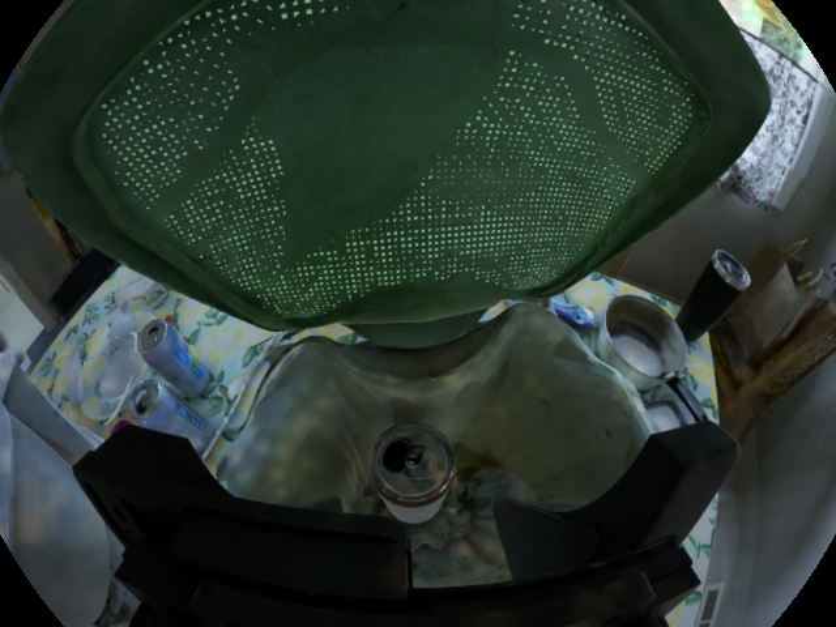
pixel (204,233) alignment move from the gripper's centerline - left 97 millimetres, up 127 millimetres
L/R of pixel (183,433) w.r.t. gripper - left
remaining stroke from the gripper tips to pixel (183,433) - 146 millimetres
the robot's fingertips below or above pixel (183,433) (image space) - below
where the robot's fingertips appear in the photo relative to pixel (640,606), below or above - above
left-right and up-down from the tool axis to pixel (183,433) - left 280 millimetres, down 97 millimetres
